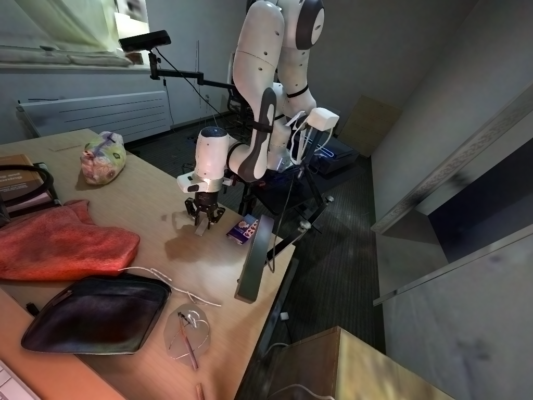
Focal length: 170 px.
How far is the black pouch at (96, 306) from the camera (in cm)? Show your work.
Real span ≈ 17.2 cm
Edges: (95, 354), (97, 275)
Apparent span = √((97 - 95)² + (354 - 275)²) = 79 px
Distance = focal length · real span / apparent span = 170 · 17.2 / 79 = 37.0 cm
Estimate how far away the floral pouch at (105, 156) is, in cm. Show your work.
Real span ≈ 17.2 cm
Edges: (81, 163), (125, 152)
Apparent span = √((125 - 81)² + (163 - 152)²) = 45 px
Distance = focal length · real span / apparent span = 170 · 17.2 / 45 = 65.0 cm
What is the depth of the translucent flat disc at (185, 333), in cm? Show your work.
Real span ≈ 12.6 cm
Edges: (168, 317), (205, 351)
Apparent span = √((205 - 168)² + (351 - 317)²) = 50 px
Distance = focal length · real span / apparent span = 170 · 12.6 / 50 = 42.8 cm
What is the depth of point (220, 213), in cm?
59.3
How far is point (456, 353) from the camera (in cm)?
77.6
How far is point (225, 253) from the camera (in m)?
0.609
